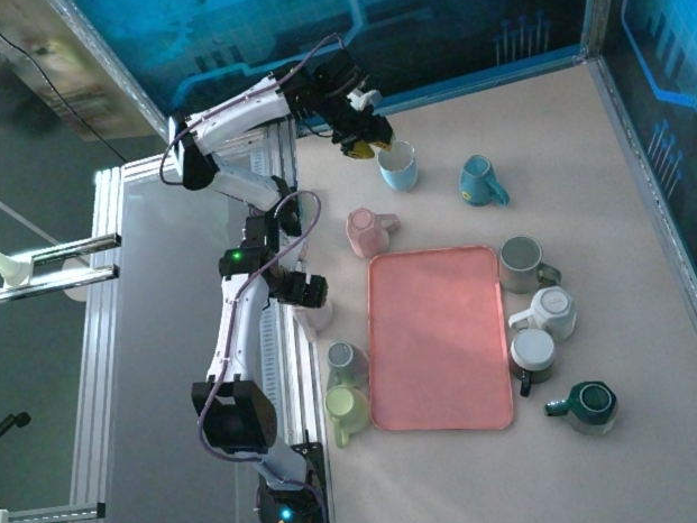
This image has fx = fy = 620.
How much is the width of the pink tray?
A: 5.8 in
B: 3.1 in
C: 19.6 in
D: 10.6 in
D
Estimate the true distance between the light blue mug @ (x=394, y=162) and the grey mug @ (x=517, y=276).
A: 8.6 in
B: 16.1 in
B
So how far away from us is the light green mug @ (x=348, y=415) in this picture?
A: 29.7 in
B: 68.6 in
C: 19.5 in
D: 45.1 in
D
